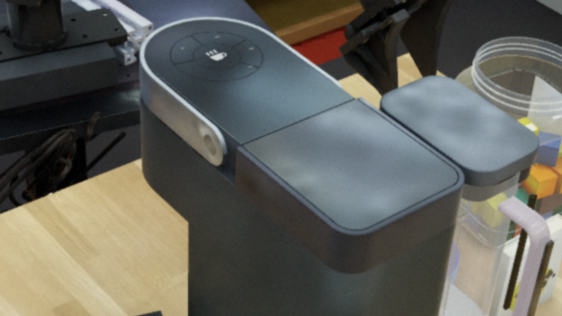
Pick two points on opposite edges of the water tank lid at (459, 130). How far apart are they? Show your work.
Real span ≈ 12.5 cm
Opposite edges: (395, 88), (528, 176)
Span in the image = √((528 − 395)² + (176 − 88)²) = 159 px
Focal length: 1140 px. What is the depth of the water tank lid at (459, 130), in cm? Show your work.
Depth = focal length × real span / span in the image = 1140 × 12.5 / 159 = 89.6 cm
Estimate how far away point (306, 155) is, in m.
0.81
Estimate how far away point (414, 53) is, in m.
1.28
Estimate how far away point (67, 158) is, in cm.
133.5
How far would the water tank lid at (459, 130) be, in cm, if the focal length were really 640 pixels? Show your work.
Depth = focal length × real span / span in the image = 640 × 12.5 / 159 = 50.3 cm
